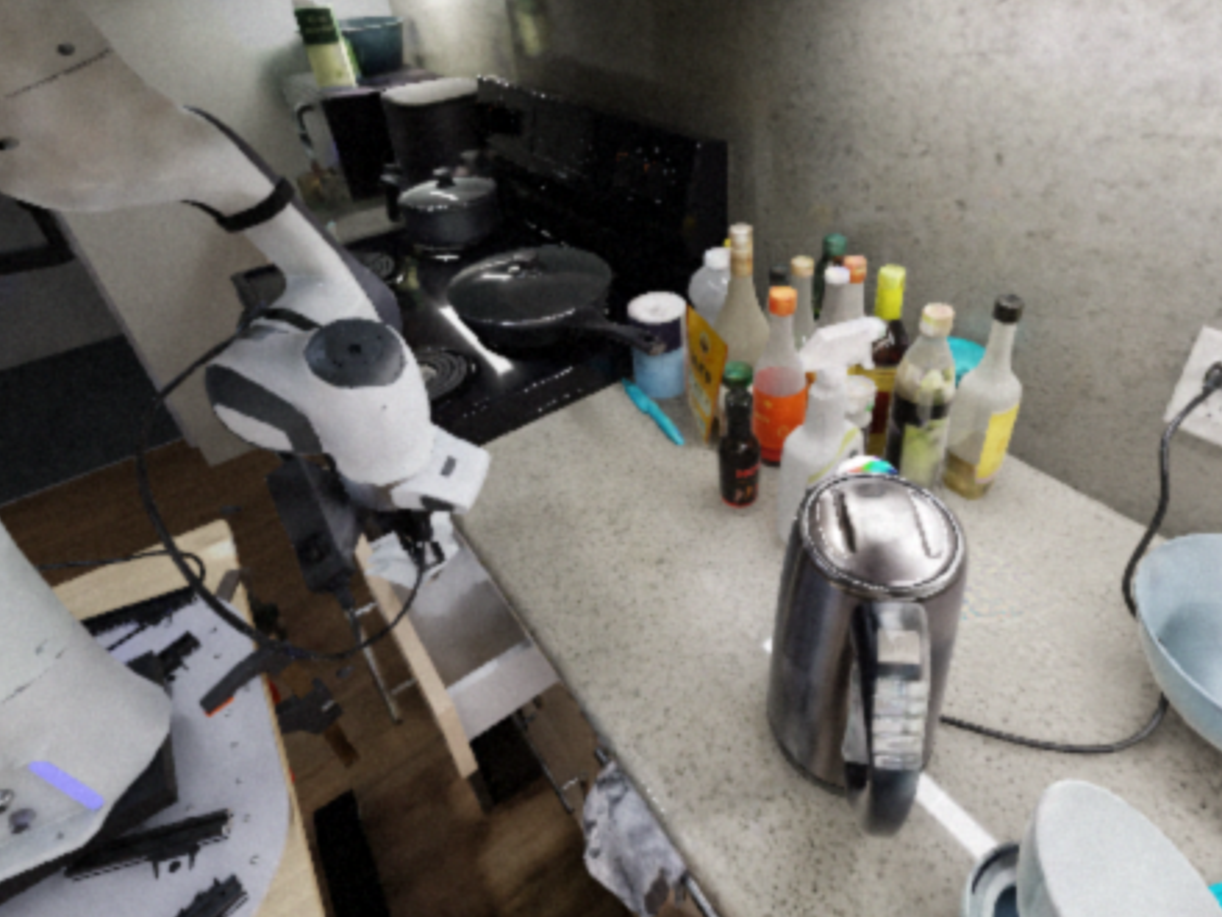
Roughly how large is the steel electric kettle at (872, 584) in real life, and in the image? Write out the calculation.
True size ~ 26.0 cm
Opposite edges: (833, 783), (895, 469)
Apparent size = sqrt((895 - 833)**2 + (783 - 469)**2) = 320 px
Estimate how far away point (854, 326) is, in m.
0.666
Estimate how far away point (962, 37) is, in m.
0.741
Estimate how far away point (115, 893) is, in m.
0.566
